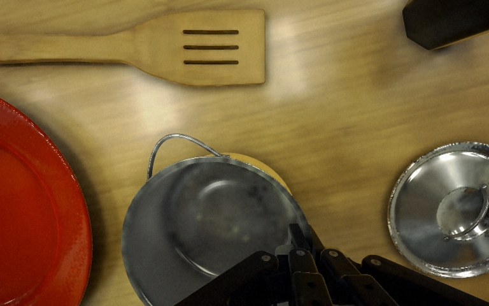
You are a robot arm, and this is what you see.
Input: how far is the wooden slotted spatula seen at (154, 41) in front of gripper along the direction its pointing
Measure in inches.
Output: 1.2
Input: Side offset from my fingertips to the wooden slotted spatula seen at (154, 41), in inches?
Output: 4.5 to the left
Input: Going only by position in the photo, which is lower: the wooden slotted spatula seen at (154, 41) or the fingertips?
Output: the fingertips
